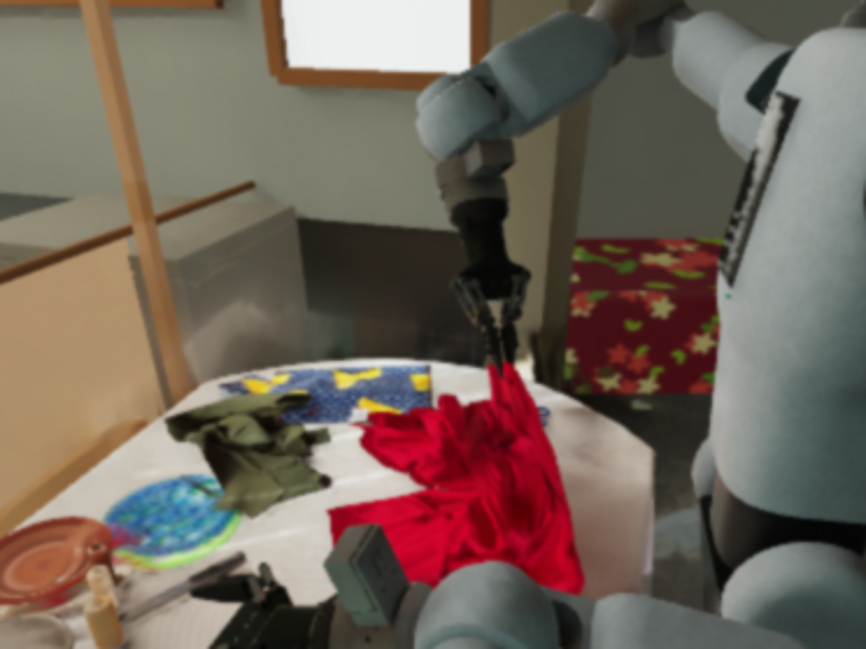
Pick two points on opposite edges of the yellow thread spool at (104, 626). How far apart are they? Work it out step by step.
Real size ~ 5.4 cm
Opposite edges: (95, 598), (111, 648)
Size in the image = sqrt((111 - 95)**2 + (648 - 598)**2) = 52 px
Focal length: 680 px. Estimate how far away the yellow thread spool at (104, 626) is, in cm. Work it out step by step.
Depth = focal length * real size / size in the image = 680 * 5.4 / 52 = 70.6 cm
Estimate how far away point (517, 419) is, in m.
0.811
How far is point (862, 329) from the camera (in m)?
0.463
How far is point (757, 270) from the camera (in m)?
0.512
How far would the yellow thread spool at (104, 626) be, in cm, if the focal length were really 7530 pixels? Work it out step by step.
Depth = focal length * real size / size in the image = 7530 * 5.4 / 52 = 782.0 cm
